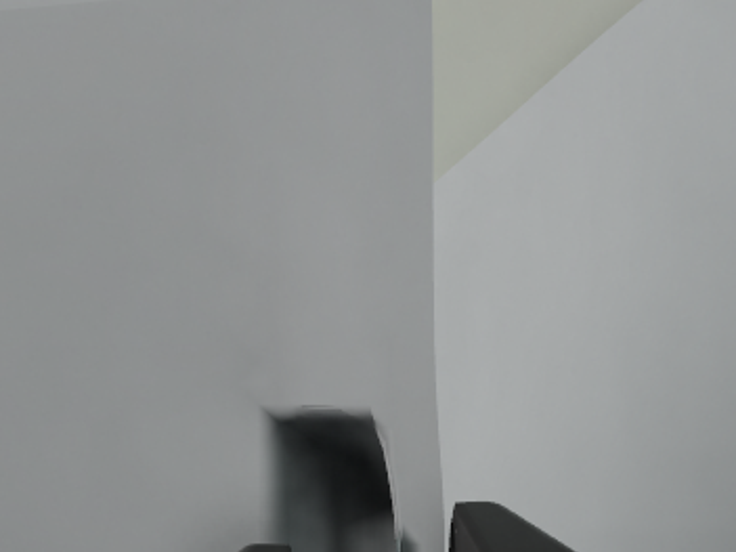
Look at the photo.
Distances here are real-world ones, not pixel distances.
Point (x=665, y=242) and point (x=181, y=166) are 27.3 cm apart.
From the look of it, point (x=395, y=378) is 9.8 cm from the camera.
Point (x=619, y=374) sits 36.1 cm from the camera.
